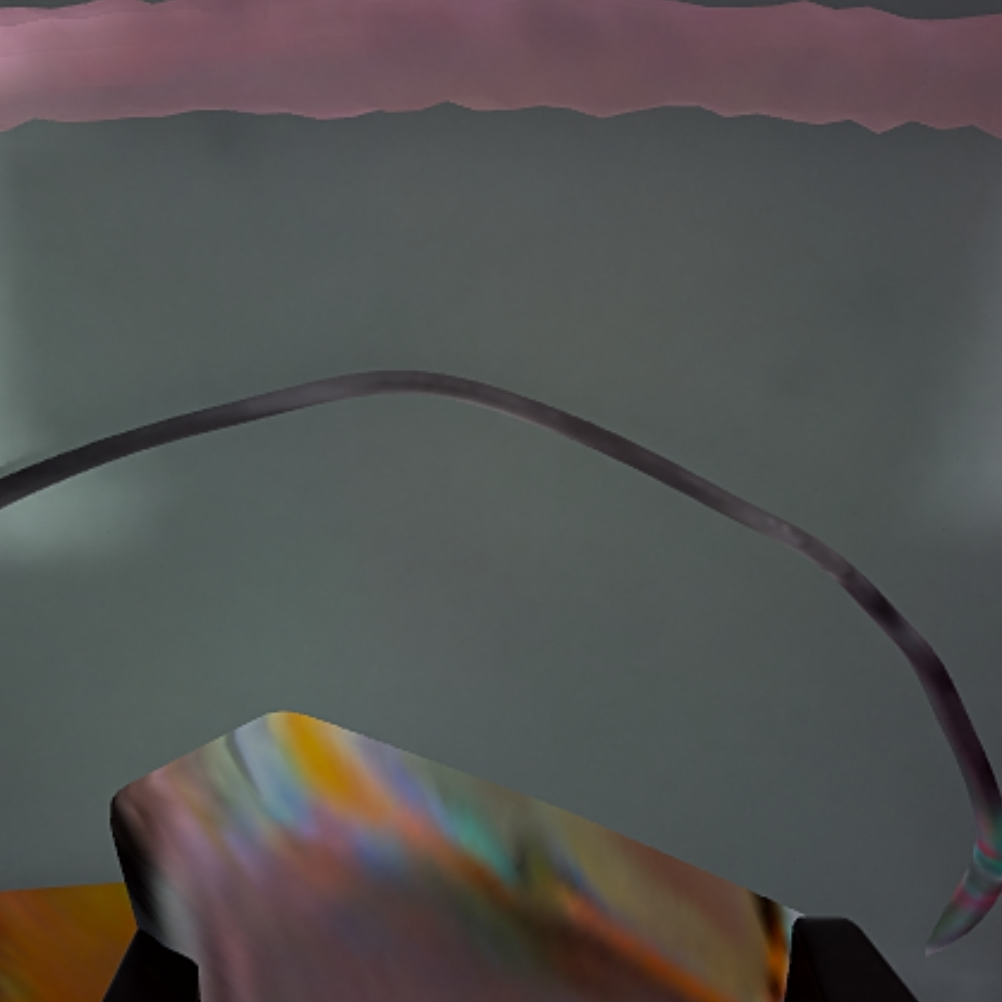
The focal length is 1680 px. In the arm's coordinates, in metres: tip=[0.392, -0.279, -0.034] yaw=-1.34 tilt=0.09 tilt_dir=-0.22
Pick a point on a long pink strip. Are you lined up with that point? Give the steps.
Long pink strip: at (556, 63)
Spot straight below the gripper: (417, 628)
Error right in the picture ≈ 0.006 m
Error up in the picture ≈ 0.055 m
Picture right, in the arm's axes = (cos(yaw), sin(yaw)) = (cos(-1.34), sin(-1.34)) = (0.229, -0.973)
Picture up, in the arm's axes = (-sin(yaw), cos(yaw)) = (0.973, 0.229)
Move = error right × picture right + error up × picture up = 0.006 × (0.229, -0.973) + 0.055 × (0.973, 0.229) = (0.055, 0.007) m
Target = tip + move = (0.392, -0.279) + (0.055, 0.007) = (0.447, -0.272) m
Distance to move = √(0.055² + 0.007²) = 0.055 m
Lined up (within 0.02 m)? 0.055 ≥ 0.02, so no
